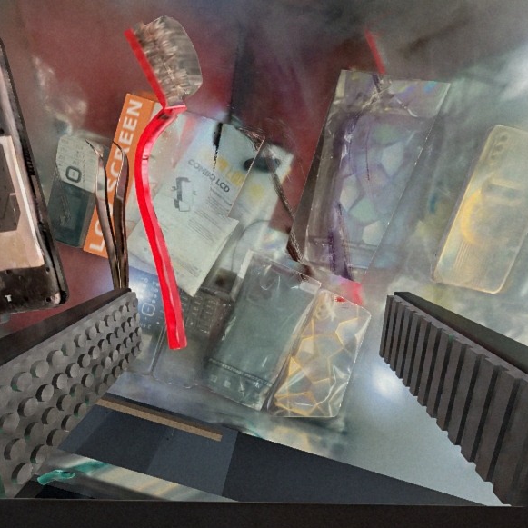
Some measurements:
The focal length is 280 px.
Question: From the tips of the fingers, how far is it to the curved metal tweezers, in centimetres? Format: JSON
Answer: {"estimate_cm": 10.8}

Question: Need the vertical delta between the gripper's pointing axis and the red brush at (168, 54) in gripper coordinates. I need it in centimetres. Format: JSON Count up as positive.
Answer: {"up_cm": 11.6}

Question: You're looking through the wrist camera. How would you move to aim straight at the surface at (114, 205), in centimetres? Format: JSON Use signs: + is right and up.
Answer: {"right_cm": -8.6, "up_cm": 4.1}

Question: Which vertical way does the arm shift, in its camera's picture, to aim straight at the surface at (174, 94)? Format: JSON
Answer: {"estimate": "up"}

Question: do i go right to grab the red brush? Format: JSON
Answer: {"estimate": false}

